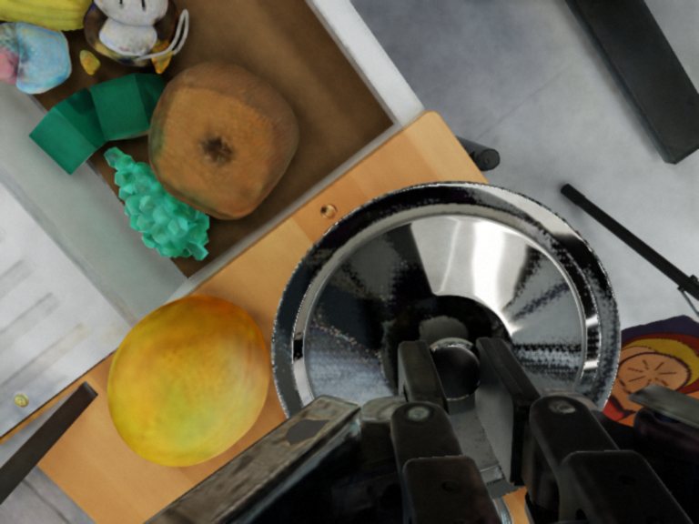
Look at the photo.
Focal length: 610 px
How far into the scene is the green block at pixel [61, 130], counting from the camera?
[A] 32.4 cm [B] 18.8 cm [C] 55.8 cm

[A]

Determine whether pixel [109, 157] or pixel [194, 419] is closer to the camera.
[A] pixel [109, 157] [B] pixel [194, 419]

[B]

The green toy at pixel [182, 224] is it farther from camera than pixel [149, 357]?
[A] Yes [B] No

[A]

